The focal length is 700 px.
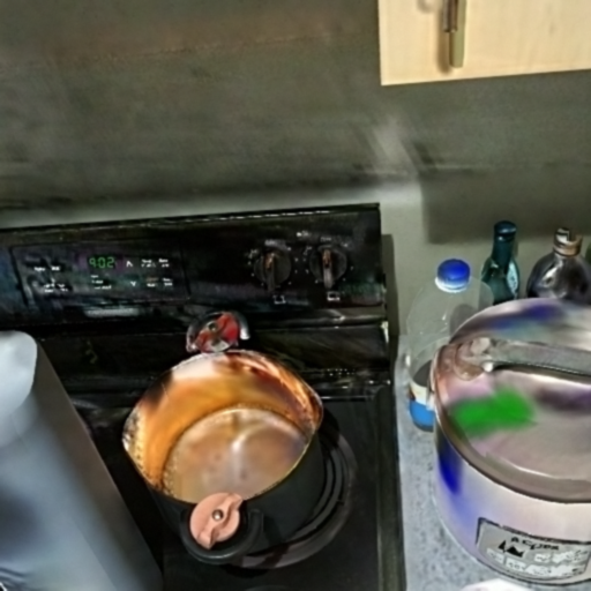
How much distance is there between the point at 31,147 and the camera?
96.0cm

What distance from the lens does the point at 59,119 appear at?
929 millimetres

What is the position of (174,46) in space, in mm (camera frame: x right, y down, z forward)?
(-147, -304, 853)

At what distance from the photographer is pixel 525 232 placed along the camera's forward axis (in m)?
1.01

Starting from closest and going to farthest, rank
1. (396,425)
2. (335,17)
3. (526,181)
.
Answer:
(335,17) < (526,181) < (396,425)

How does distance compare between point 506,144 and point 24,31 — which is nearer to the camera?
point 24,31

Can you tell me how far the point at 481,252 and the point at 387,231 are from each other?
0.15 metres

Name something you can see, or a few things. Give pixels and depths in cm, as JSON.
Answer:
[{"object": "open cooking pot", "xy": [259, 468], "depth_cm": 92.7}]

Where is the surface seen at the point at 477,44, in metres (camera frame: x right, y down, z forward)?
(0.139, -0.192, 0.535)

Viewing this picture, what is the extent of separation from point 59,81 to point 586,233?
75.5 centimetres

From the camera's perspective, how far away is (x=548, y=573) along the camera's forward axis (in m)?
0.78

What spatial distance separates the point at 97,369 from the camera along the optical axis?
3.542ft

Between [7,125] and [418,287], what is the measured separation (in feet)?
2.10

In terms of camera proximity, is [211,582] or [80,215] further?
[80,215]

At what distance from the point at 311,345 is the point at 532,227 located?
36.2 cm

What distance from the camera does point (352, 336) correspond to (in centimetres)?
100.0

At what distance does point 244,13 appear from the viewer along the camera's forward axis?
0.82 m

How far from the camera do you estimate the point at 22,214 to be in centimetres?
103.9
